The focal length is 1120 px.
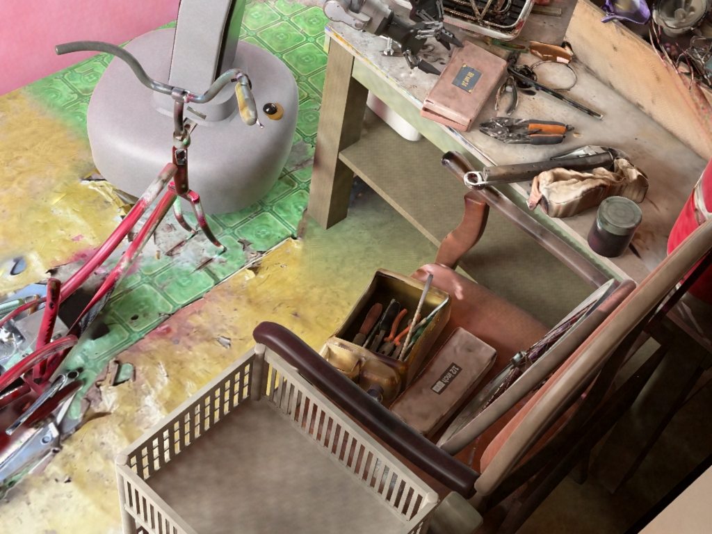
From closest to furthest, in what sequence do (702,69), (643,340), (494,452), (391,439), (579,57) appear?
(494,452)
(391,439)
(643,340)
(702,69)
(579,57)

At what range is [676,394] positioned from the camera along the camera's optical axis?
2441mm

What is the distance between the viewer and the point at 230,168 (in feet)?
9.950

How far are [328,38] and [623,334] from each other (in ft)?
4.300

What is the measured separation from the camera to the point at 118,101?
3100 mm

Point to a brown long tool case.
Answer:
(466, 363)

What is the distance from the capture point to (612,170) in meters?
2.495

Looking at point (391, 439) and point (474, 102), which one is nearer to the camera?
point (391, 439)

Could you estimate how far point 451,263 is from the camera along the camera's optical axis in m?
2.729

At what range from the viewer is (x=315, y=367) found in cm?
215.7

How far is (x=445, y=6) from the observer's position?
9.041 ft

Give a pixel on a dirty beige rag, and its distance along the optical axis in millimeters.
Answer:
(628, 182), 2425 millimeters

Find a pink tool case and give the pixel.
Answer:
(451, 92)

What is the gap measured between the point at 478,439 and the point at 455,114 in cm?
72.5

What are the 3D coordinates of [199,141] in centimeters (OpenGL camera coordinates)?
(-42.2, 34.0, -304.3)

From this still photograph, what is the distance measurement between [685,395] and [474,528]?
0.731 meters

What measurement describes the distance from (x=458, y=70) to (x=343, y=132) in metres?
0.448

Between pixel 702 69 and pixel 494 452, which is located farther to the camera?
pixel 702 69

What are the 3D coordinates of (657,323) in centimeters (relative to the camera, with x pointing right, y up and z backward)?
(62.4, -11.7, -232.6)

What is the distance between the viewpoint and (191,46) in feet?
9.517
